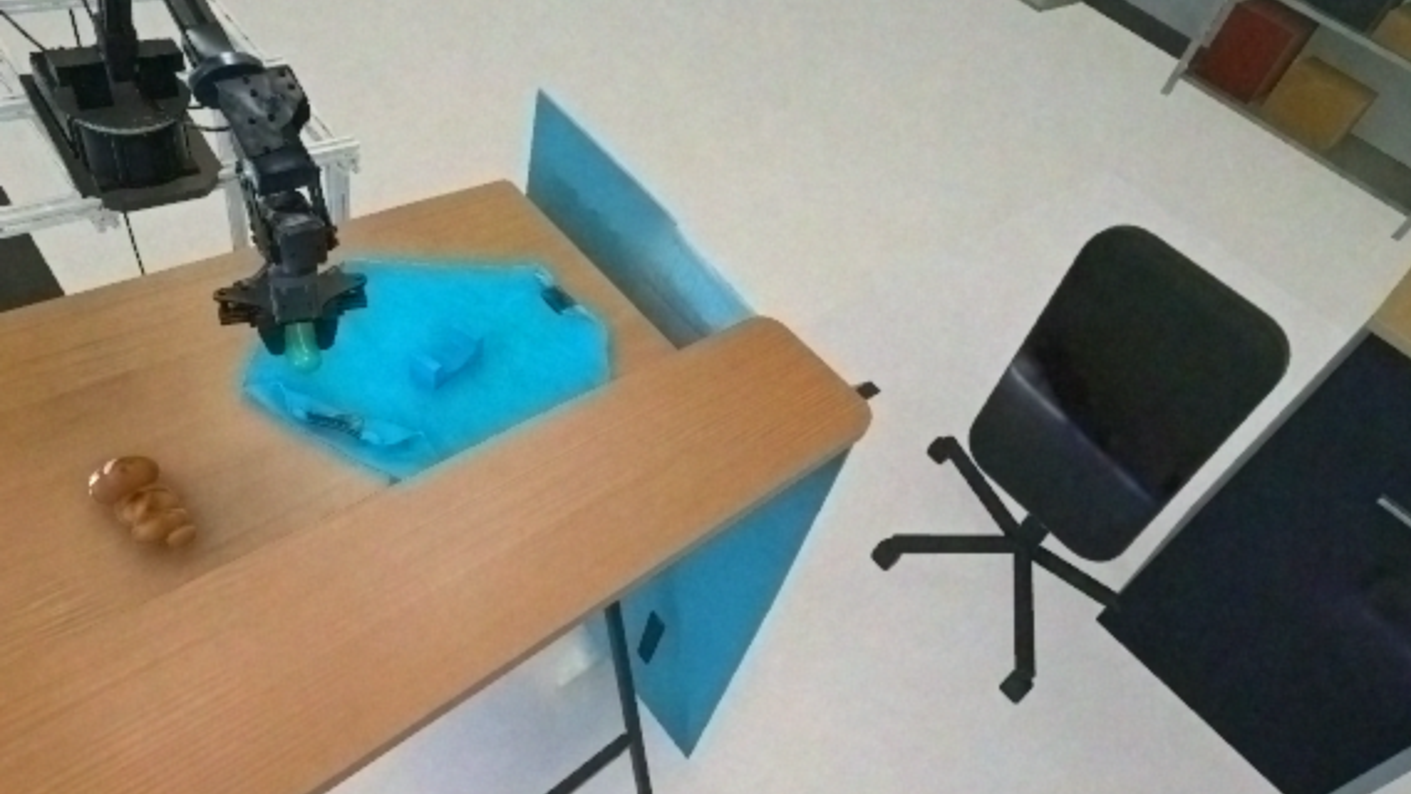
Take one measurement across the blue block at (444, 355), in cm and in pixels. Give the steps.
Real size ≈ 6.6 cm
Opposite edges: (415, 377), (478, 332)
Size in pixels = √((478 − 415)² + (377 − 332)²) = 77 px
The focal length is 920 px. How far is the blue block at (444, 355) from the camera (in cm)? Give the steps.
Depth = focal length × real size ÷ size in pixels = 920 × 6.6 ÷ 77 = 78.9 cm
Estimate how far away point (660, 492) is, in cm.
64.9
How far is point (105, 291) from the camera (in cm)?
80.0
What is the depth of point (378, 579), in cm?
54.9
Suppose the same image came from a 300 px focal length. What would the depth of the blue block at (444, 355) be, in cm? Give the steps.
Depth = focal length × real size ÷ size in pixels = 300 × 6.6 ÷ 77 = 25.7 cm
